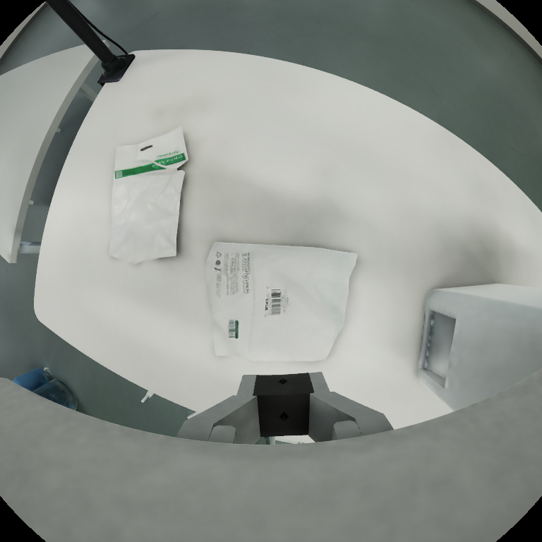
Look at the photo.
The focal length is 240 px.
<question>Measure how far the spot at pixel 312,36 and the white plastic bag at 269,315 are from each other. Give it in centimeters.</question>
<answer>~167.8 centimeters</answer>
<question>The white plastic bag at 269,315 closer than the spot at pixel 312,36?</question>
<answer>yes</answer>
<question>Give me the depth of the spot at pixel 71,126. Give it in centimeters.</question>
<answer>~104.1 centimeters</answer>
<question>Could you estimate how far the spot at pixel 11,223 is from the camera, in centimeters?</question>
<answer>~32.5 centimeters</answer>
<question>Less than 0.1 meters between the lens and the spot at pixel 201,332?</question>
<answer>no</answer>
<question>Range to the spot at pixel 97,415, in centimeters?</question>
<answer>~114.6 centimeters</answer>
